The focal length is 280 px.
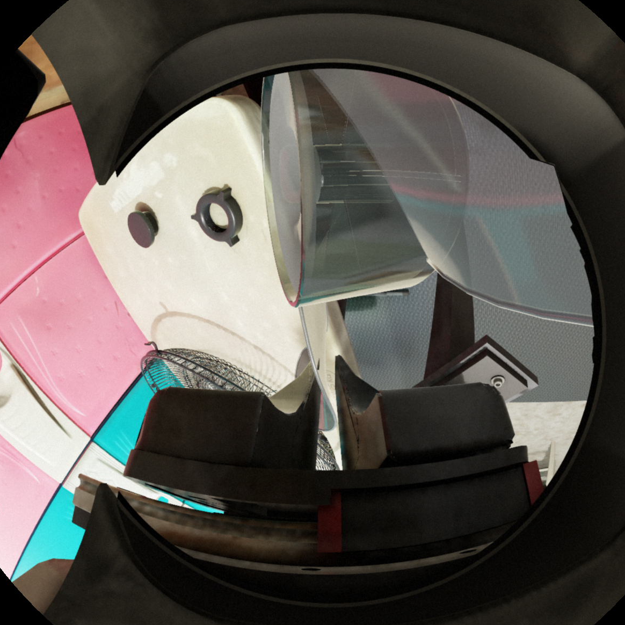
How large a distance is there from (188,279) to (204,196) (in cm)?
15.1

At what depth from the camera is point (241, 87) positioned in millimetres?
783

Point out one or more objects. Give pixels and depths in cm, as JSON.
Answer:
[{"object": "dark round cap", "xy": [139, 224], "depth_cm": 30.0}, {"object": "black wire grille", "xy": [141, 364], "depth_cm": 46.4}, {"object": "black ring nut", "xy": [234, 212], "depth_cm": 24.8}]

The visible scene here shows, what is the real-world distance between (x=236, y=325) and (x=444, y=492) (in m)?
0.377

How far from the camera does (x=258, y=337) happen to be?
0.380 metres

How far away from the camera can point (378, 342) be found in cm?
131.8

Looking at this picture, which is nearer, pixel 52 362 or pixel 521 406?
pixel 52 362

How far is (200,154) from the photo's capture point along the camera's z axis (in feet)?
0.756

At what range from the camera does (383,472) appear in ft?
0.094

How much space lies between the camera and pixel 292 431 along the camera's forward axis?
0.061 metres

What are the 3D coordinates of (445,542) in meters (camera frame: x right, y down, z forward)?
(0.017, 0.031, 0.026)

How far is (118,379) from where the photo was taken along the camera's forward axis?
1.772ft

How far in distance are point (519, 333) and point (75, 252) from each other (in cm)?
147.2

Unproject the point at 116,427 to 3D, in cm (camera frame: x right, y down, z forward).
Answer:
(-47.3, 27.1, 52.1)

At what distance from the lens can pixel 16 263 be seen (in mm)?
332

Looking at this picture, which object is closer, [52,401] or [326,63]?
[326,63]

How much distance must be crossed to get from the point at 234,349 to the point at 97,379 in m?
0.378

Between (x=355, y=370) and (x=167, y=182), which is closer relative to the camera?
(x=167, y=182)
